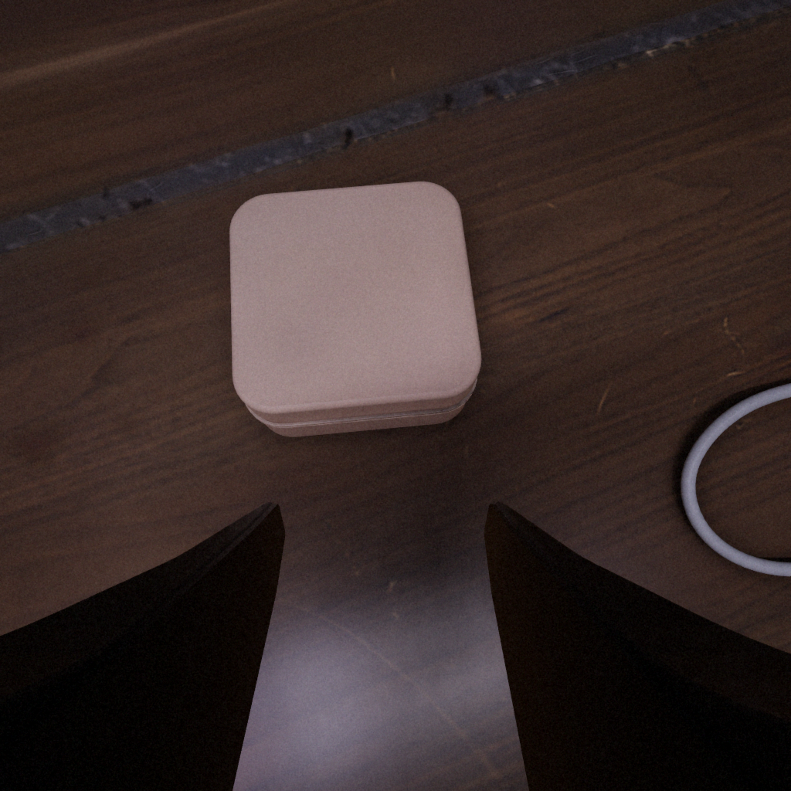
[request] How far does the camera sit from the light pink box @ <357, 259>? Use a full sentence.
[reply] The depth of the light pink box @ <357, 259> is 9.3 inches.
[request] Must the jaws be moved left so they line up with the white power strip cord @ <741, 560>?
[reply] no
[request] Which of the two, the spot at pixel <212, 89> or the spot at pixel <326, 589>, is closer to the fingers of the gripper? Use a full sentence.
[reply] The fingertips lie closer to one of the spot at pixel <212, 89> and the spot at pixel <326, 589>: the spot at pixel <326, 589>.
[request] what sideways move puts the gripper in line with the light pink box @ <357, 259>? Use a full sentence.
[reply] To be in line with the light pink box @ <357, 259>, the fingertips should slide 0.5 inches left.
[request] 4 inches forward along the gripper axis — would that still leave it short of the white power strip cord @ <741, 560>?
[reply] no
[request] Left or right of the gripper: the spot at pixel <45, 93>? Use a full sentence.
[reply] To bring the tool in line with the spot at pixel <45, 93>, nudge it left.
